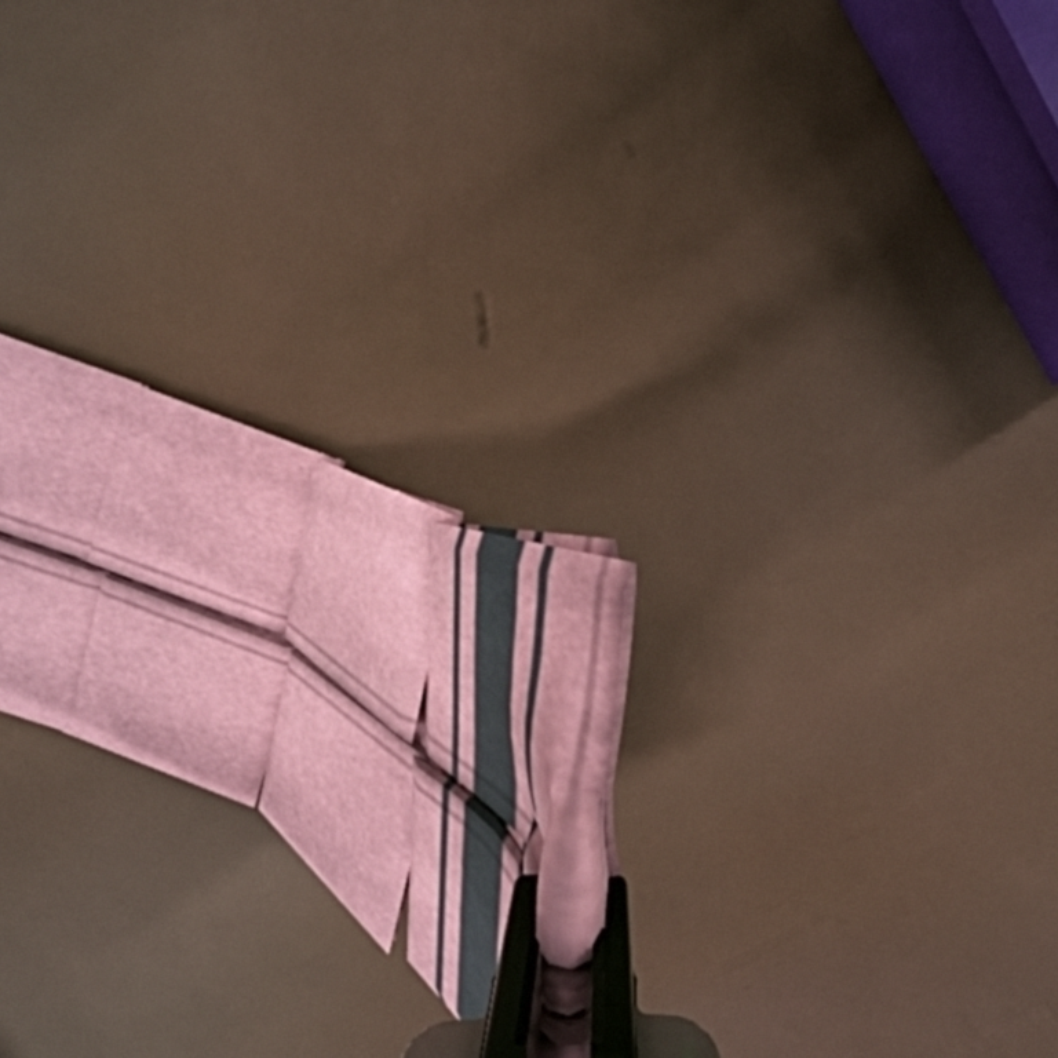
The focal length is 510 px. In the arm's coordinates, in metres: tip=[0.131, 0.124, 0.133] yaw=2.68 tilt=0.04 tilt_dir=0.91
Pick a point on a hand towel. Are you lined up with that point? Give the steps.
Hand towel: at (346, 597)
Spot straight below the gripper: (588, 676)
Offset right in the picture ≈ -0.088 m
Offset up in the picture ≈ 0.046 m
Picture right, in the arm's axes = (cos(yaw), sin(yaw)) = (cos(2.68), sin(2.68)) = (-0.895, 0.445)
Picture up, in the arm's axes = (-sin(yaw), cos(yaw)) = (-0.445, -0.895)
Move = offset right · picture right + offset up · picture up = -0.088 · (-0.895, 0.445) + 0.046 · (-0.445, -0.895) = (0.058, -0.080) m
Target = tip + move = (0.131, 0.124) + (0.058, -0.080) = (0.189, 0.044) m
Length of the move = √(0.058² + (-0.080)²) = 0.099 m
Lined up (within 0.02 m)? 0.099 ≥ 0.02, so no
